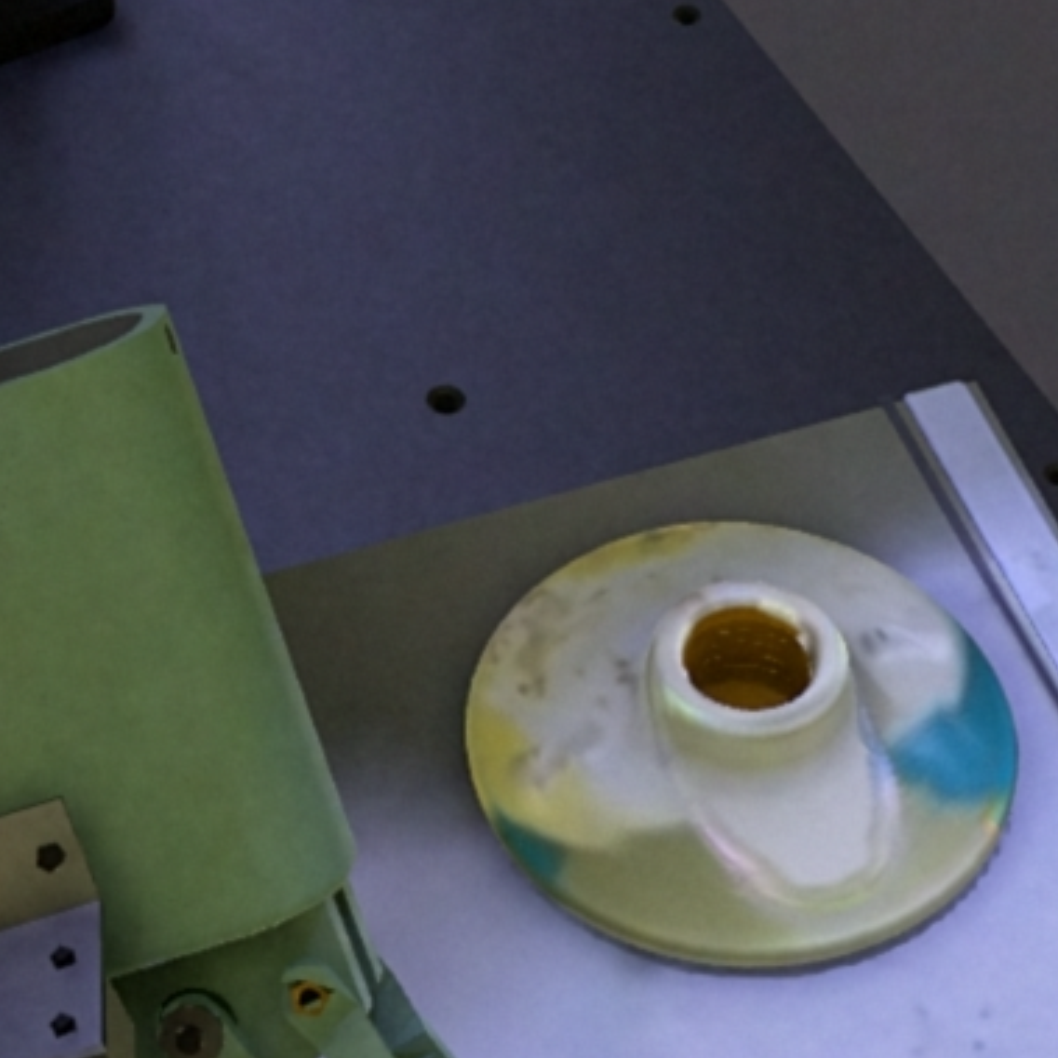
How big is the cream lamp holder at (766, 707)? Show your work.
Physical size ≈ 11.5 cm
Edge pixels: (466, 743), (1018, 743)
Size in the image = 1018 − 466 = 552 px
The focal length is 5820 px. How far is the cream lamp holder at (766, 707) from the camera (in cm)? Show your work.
Depth = focal length × physical size / size in the image = 5820 × 11.5 / 552 = 121.2 cm
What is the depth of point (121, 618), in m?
0.890
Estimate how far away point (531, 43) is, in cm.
193.8
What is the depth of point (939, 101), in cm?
246.8
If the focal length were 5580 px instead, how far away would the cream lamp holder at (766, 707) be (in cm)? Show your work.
Depth = focal length × physical size / size in the image = 5580 × 11.5 / 552 = 116.2 cm
